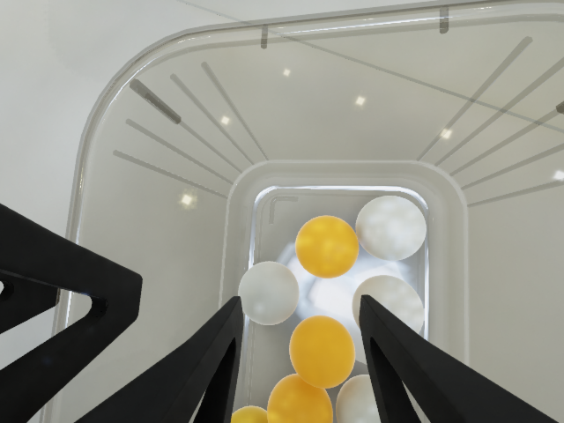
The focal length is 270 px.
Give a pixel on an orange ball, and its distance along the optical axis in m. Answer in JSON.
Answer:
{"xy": [331, 352], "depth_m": 0.149}

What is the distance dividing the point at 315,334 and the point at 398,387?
0.249 ft

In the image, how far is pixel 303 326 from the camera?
0.537 feet

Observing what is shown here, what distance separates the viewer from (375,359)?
8.9 centimetres

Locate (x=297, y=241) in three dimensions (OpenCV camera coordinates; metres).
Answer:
(0.010, 0.019, 0.170)

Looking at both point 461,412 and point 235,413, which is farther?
point 235,413

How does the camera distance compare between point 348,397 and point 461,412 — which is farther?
point 348,397

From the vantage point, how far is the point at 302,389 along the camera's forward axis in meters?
0.158

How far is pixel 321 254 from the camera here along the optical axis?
155 mm

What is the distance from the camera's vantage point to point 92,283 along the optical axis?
0.219 feet

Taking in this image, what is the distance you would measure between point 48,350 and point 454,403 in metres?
0.084

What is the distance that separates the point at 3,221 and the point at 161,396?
0.042m

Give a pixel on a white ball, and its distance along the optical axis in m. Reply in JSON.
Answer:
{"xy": [384, 221], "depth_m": 0.151}

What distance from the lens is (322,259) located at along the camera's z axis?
0.156m

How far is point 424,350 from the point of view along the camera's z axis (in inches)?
2.53

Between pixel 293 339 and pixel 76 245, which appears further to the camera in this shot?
pixel 293 339

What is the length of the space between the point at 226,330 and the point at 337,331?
9.6 cm

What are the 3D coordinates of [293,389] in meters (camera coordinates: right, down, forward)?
(0.007, 0.106, 0.159)

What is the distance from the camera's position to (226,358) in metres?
0.091
